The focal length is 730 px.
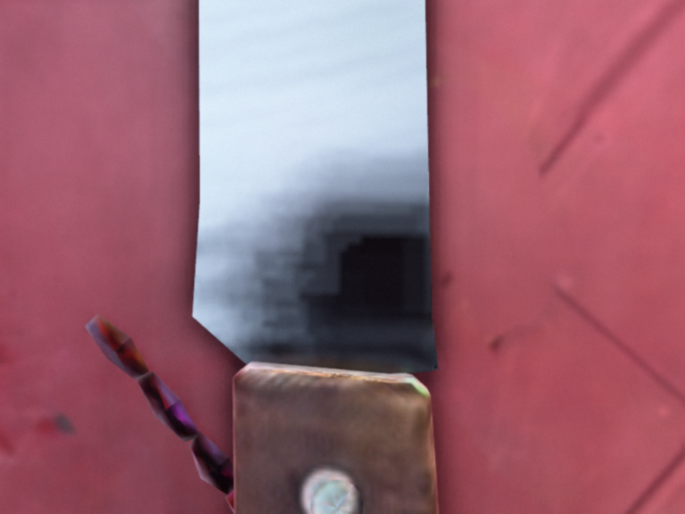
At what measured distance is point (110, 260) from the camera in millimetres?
101

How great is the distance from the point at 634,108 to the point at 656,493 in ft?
0.172

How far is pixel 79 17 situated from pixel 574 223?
0.238 ft

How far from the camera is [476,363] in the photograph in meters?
0.100

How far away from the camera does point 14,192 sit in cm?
10.1

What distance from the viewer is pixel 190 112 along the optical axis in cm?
10.0

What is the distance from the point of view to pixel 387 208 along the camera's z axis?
0.089 m

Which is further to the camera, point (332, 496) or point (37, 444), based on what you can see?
point (37, 444)

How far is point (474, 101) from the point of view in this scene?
99 mm

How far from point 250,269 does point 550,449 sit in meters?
0.048

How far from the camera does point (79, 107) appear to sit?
100mm

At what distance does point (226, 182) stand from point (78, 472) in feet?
0.154

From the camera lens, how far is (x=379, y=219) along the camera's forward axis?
3.51 inches

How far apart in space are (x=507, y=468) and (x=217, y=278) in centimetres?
4.8

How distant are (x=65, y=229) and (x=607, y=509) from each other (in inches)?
3.30

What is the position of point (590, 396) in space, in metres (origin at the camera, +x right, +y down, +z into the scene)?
(0.034, 0.019, 0.100)

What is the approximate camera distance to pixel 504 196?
99 mm

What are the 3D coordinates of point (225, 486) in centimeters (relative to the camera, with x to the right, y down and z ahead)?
(-1.6, 3.1, 10.0)

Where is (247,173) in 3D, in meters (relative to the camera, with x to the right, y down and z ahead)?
(-0.012, -0.010, 0.090)
